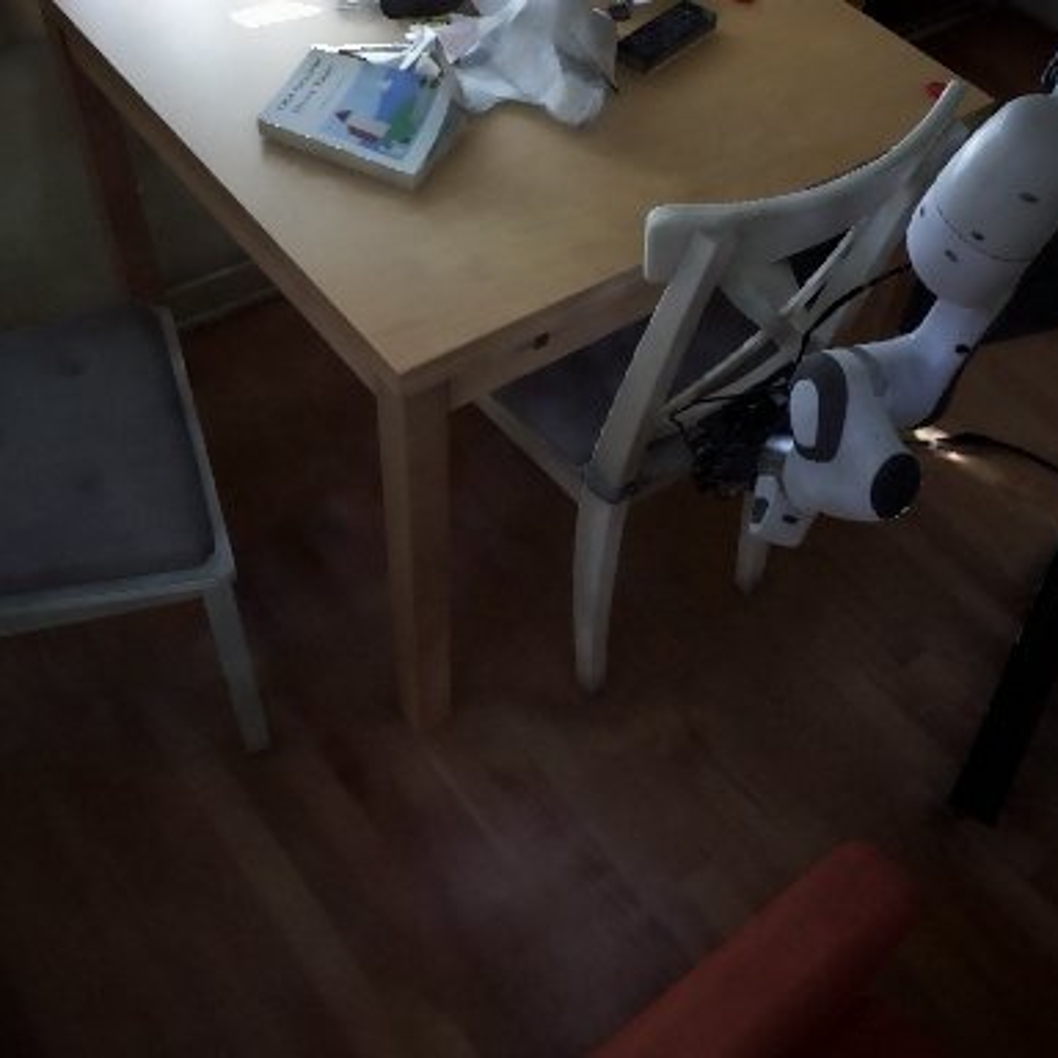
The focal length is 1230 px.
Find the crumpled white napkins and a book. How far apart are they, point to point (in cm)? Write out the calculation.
Crumpled white napkins: at (433, 59), depth: about 140.9 cm
Book: at (378, 117), depth: about 136.4 cm
Gap in the image plane: about 9.8 cm
Depth gap = 140.9 - 136.4 = 4.5 cm
Straight-line distance = sqrt(gap in the image plane^2 + depth gap^2) = sqrt(9.8^2 + 4.5^2) = 10.8 cm
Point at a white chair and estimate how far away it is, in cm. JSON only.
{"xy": [144, 588], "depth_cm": 133.8}
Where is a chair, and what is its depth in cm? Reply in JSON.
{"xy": [792, 221], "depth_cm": 115.5}
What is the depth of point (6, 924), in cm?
154.3
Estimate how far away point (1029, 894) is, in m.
1.704
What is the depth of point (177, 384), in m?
1.525
